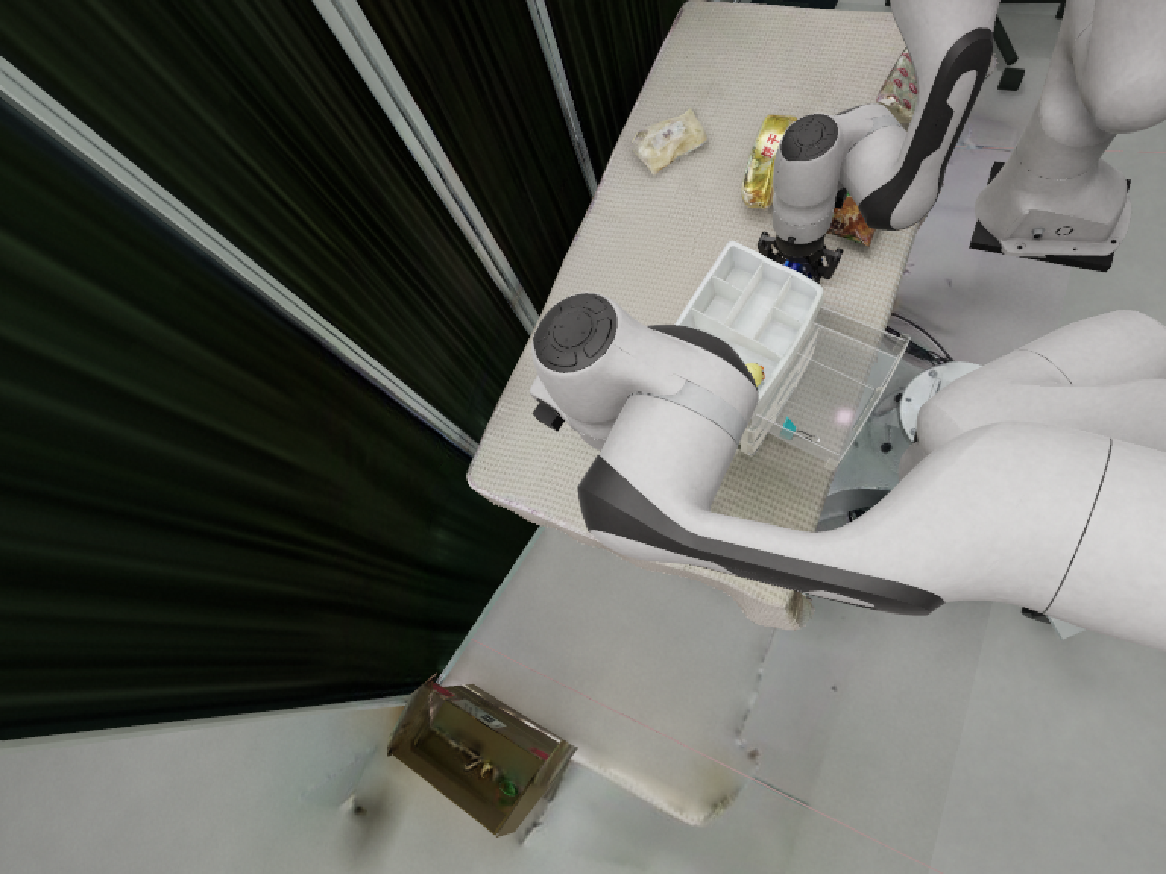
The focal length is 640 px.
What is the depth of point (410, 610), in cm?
141.0
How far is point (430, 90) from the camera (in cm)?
122.9
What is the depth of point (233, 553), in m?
0.888
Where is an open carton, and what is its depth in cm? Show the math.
Location: (442, 715)
Edges: (409, 698), (541, 795)
Apparent size = √((541 - 409)² + (795 - 698)²) = 164 px
Real size ≈ 38.7 cm
Depth = focal length × real size / apparent size = 640 × 38.7 / 164 = 151.0 cm
